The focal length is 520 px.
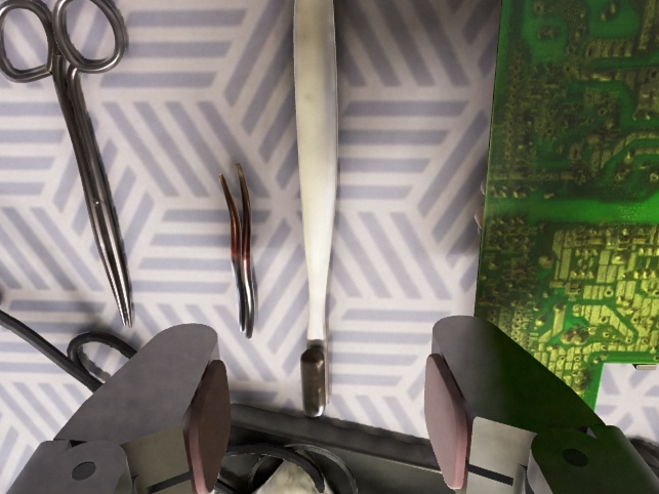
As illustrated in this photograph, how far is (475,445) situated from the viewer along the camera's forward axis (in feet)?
0.428

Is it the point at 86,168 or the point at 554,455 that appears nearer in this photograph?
the point at 554,455

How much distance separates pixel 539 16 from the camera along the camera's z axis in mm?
157

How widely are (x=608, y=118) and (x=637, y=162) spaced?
0.061ft

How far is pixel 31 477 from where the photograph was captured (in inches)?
4.35

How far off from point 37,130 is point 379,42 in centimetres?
15.1

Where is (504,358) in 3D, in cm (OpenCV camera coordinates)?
(4.9, 3.1, 14.8)

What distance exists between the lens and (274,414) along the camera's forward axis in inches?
10.33

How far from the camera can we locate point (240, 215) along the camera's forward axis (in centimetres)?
23.0

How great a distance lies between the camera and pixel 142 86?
212mm

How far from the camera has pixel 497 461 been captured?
0.129 metres

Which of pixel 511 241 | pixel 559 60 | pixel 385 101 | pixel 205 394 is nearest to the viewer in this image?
pixel 205 394

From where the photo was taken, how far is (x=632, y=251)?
0.185 metres

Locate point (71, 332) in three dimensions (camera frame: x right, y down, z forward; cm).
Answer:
(-12.7, 4.2, 25.5)

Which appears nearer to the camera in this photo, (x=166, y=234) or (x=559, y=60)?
(x=559, y=60)

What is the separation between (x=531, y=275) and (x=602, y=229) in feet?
0.092

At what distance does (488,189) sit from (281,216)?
91 mm
